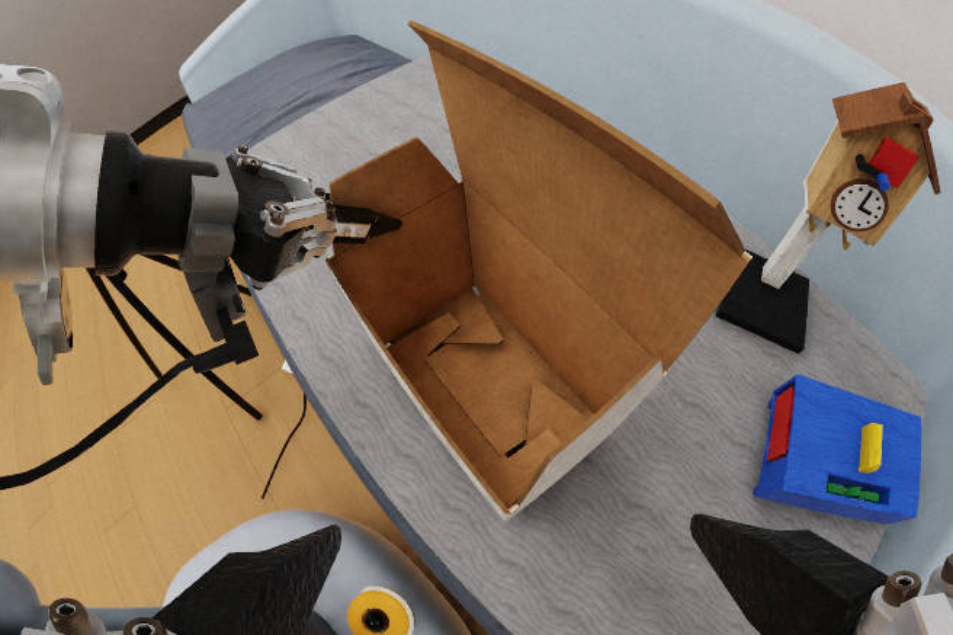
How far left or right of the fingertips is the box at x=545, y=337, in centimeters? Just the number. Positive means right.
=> +4
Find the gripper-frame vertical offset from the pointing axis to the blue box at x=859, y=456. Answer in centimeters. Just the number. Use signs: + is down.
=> +7
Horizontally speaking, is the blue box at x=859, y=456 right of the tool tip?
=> Yes.
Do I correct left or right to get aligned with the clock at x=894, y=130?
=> right
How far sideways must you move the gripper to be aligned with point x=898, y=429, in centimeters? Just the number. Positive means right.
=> +38
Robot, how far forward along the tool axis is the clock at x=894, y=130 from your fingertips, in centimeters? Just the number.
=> 5
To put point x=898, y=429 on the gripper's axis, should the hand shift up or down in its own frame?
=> down
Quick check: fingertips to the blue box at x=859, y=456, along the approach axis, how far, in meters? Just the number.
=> 0.15
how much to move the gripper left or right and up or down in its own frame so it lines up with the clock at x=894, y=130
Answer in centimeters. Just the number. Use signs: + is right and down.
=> (+26, -17)
